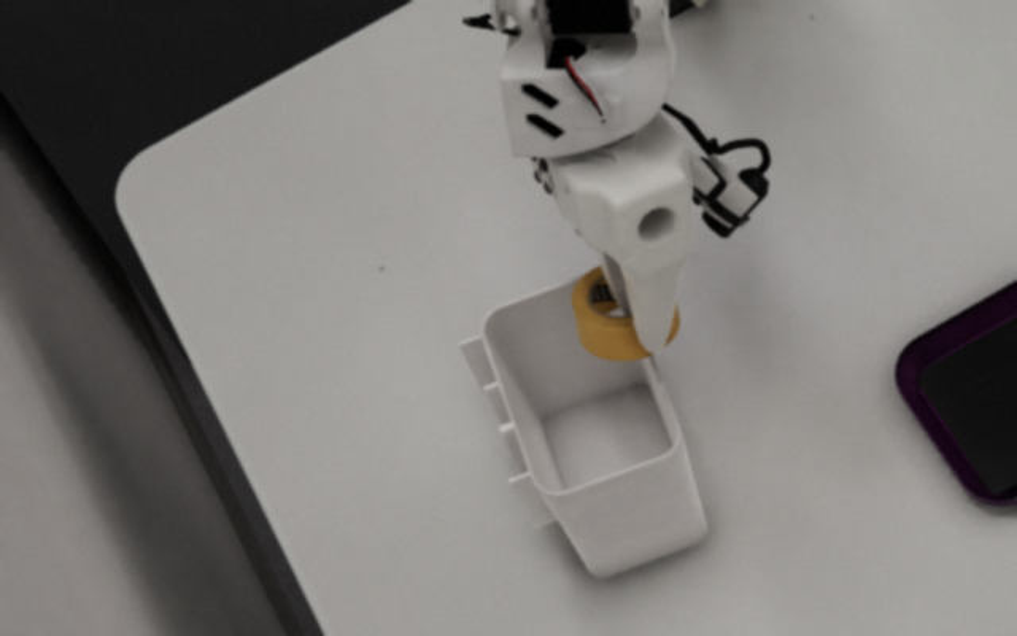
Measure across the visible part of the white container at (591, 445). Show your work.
Actual size ~ 12.9 cm
Endpoints: (534, 291), (636, 565)
Size in the image = sqrt((636 - 534)**2 + (565 - 291)**2) = 292 px
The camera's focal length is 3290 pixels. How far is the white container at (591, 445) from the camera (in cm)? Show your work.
Distance from the camera = focal length * actual size / size in the image = 3290 * 12.9 / 292 = 145.3 cm
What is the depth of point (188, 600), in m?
1.67
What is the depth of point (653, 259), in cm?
124.4
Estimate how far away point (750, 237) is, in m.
1.48
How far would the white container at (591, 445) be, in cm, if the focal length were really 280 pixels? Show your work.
Distance from the camera = focal length * actual size / size in the image = 280 * 12.9 / 292 = 12.4 cm
